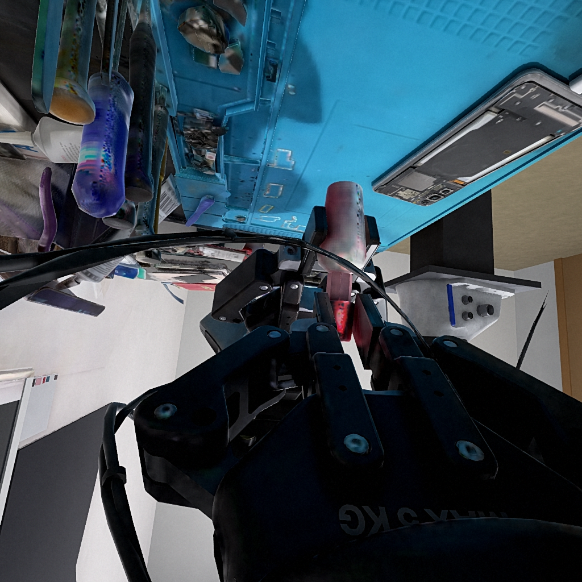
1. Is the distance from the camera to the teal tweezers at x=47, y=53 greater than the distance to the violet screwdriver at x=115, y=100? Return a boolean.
false
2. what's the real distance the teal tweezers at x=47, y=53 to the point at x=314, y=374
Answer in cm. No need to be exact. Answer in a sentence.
The actual distance between the teal tweezers at x=47, y=53 and the point at x=314, y=374 is close to 10 cm.
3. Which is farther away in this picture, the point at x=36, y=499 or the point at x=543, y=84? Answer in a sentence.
From the camera's viewpoint, the farther of the point at x=36, y=499 and the point at x=543, y=84 is the point at x=36, y=499.
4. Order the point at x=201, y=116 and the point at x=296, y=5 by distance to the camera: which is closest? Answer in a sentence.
In the depth comparison of the point at x=201, y=116 and the point at x=296, y=5, the closer one is the point at x=296, y=5.
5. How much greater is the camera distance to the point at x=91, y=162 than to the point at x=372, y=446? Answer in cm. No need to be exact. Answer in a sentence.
Measured from the camera, the point at x=91, y=162 sits behind the point at x=372, y=446 by 4 cm.
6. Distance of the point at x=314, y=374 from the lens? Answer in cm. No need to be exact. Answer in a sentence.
Along the camera's viewing axis, the point at x=314, y=374 is 10 cm out.
